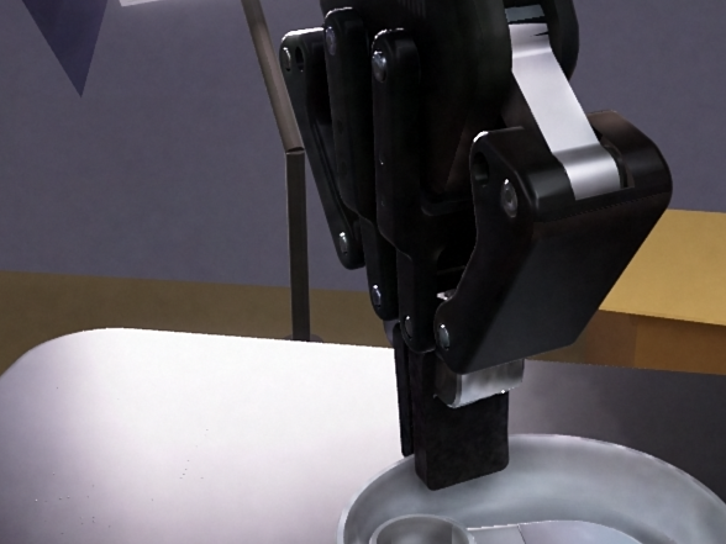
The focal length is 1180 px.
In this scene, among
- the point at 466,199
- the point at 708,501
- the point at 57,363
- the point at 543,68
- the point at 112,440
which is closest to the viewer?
the point at 543,68

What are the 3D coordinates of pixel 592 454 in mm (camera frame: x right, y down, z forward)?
(55, 44, 279)

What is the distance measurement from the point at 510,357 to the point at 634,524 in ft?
0.23

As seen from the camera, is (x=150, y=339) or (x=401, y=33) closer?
(x=401, y=33)

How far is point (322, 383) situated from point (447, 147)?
18.89 inches

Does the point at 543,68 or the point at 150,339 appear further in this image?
the point at 150,339

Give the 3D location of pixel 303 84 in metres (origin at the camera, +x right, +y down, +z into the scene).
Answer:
(-0.014, -0.044, 0.282)

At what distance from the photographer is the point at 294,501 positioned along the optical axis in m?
0.58

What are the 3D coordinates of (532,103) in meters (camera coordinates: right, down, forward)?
(0.028, -0.028, 0.199)

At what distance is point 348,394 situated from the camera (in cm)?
67.6

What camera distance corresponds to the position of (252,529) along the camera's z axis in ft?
1.82

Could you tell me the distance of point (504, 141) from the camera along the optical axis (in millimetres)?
197

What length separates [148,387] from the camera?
688 millimetres

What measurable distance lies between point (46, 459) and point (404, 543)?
1.336 ft

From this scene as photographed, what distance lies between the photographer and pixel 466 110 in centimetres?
20.9

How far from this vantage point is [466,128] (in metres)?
0.21

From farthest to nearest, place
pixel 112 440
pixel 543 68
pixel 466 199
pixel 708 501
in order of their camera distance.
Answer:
pixel 112 440
pixel 708 501
pixel 466 199
pixel 543 68

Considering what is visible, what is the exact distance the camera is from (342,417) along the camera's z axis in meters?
0.65

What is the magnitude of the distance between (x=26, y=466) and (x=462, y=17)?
474 mm

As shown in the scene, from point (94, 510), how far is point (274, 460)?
0.310 feet

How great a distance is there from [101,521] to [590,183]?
428 mm

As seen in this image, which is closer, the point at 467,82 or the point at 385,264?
the point at 467,82

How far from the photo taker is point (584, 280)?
211 millimetres
